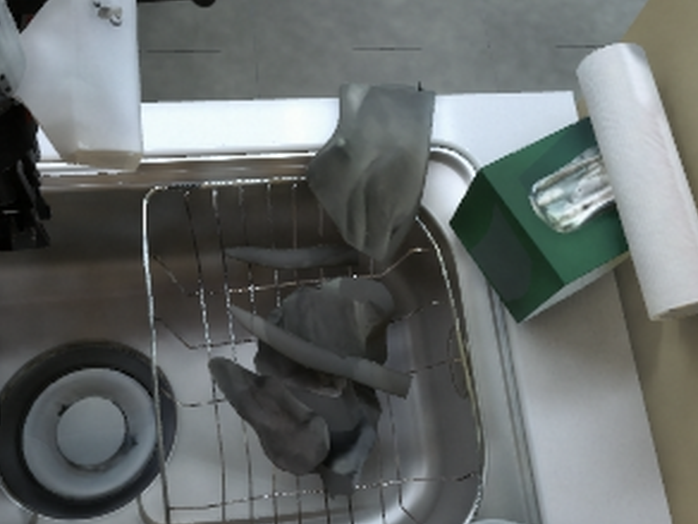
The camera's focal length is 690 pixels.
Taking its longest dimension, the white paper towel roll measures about 22.1 cm.
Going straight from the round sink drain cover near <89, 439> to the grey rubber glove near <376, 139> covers 45.7 cm.
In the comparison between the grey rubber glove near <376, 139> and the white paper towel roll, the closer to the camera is the white paper towel roll.
